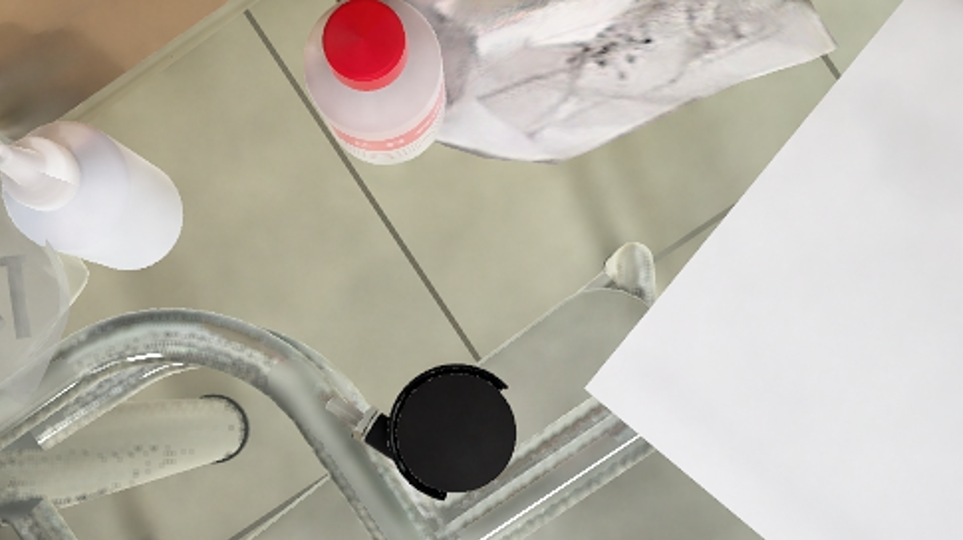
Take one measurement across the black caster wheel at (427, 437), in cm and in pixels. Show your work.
Physical span ≈ 4.1 cm
Edges: (411, 379), (445, 498)
Span in pixels = √((445 − 411)² + (498 − 379)²) = 124 px
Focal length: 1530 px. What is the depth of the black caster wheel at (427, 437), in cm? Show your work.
Depth = focal length × physical span ÷ span in pixels = 1530 × 4.1 ÷ 124 = 50.6 cm
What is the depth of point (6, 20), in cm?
42.7
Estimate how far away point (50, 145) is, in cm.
41.7
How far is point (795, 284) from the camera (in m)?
0.521
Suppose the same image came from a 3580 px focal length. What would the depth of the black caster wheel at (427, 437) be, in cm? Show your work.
Depth = focal length × physical span ÷ span in pixels = 3580 × 4.1 ÷ 124 = 118.4 cm
